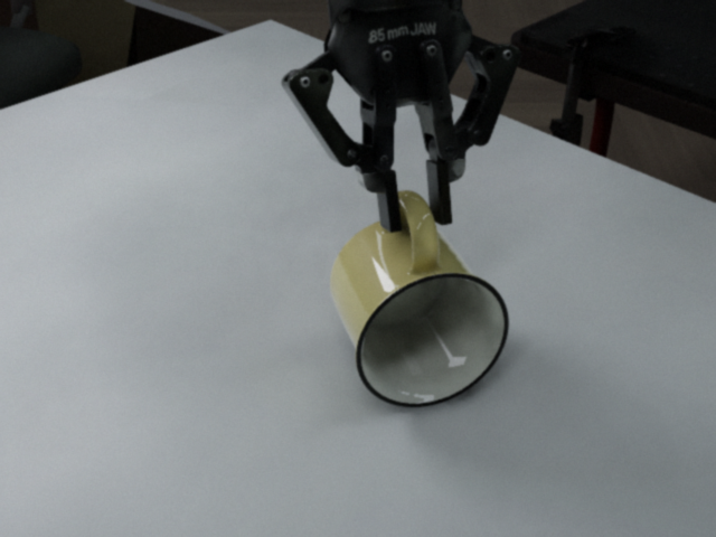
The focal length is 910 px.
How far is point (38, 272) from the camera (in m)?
0.685
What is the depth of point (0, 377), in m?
0.591
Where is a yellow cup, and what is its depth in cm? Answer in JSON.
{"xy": [452, 318], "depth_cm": 59.9}
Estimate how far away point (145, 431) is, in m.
0.550
